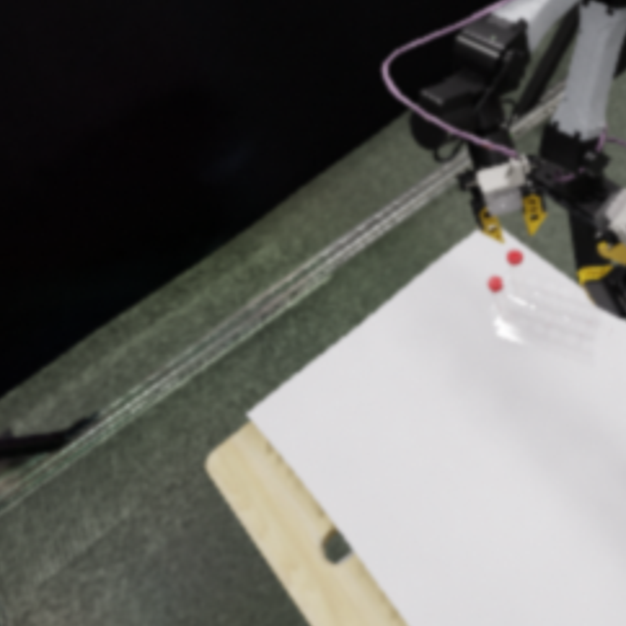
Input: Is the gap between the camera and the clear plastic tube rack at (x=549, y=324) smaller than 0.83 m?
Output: nope
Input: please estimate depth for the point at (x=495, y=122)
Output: approximately 1.13 m
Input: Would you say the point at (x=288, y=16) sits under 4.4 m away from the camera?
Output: yep
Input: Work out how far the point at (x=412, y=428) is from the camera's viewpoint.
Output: approximately 1.32 m
